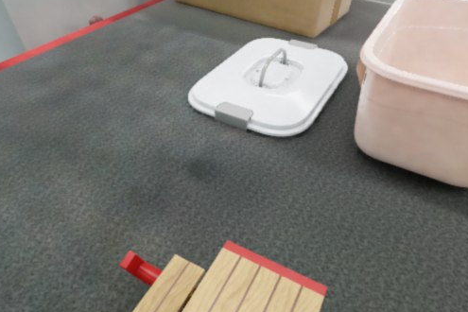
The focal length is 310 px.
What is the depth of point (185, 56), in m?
0.675
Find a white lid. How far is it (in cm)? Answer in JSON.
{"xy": [280, 72], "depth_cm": 58.2}
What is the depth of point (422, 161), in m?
0.391
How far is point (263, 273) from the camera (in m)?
0.206
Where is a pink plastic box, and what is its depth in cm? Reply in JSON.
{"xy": [451, 98], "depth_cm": 32.0}
